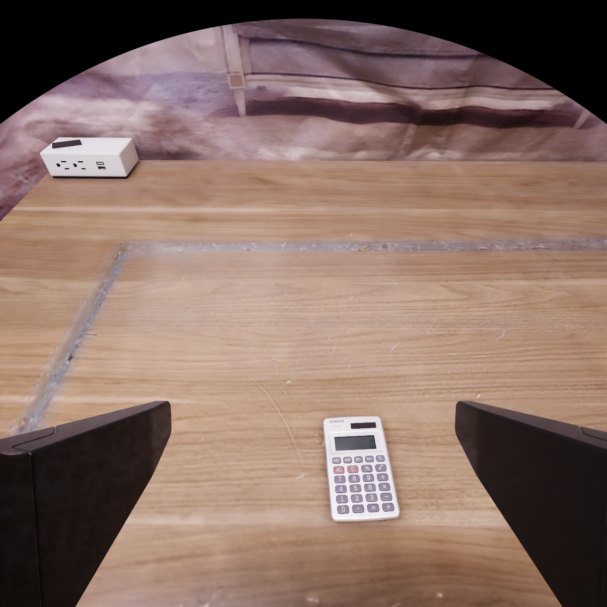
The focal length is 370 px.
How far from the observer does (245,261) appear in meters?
0.517

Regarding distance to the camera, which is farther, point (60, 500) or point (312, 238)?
point (312, 238)

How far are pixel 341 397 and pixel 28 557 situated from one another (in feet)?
1.079

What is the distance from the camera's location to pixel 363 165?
71.2 centimetres

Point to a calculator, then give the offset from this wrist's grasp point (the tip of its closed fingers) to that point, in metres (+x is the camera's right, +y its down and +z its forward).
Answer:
(370, 484), offset (0.053, 0.117, 0.197)

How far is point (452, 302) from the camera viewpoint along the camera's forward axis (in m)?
0.464

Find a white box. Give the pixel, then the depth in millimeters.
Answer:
[66,154], 640 millimeters

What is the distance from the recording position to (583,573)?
6.6 cm

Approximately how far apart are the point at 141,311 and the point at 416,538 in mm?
375

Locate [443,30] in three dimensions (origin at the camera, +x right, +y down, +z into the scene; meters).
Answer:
(0.005, -0.010, 0.014)

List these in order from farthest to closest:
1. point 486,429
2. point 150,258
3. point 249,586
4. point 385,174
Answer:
1. point 385,174
2. point 150,258
3. point 249,586
4. point 486,429

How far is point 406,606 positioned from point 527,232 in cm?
52.3

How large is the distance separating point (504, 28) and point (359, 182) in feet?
2.274

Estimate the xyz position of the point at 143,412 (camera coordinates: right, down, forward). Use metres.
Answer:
(-0.041, 0.028, 0.094)

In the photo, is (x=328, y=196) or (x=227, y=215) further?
(x=328, y=196)

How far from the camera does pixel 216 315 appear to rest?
44.9 centimetres

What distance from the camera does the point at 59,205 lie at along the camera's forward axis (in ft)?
2.008

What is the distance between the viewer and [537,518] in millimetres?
77

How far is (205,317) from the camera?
446 mm
